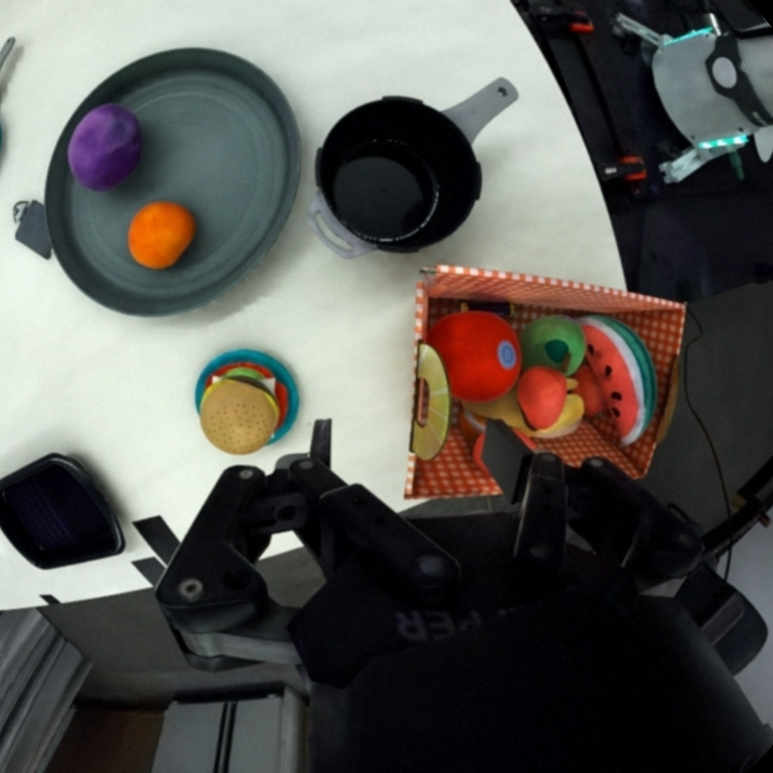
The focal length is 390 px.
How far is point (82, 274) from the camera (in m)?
0.29
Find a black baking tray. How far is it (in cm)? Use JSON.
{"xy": [41, 515], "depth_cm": 40.5}
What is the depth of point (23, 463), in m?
0.38
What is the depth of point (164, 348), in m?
0.35
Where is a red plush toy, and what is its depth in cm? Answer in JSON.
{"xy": [492, 348], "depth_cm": 27.4}
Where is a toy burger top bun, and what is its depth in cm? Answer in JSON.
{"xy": [229, 407], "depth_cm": 29.6}
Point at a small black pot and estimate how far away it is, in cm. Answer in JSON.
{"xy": [424, 178], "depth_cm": 30.4}
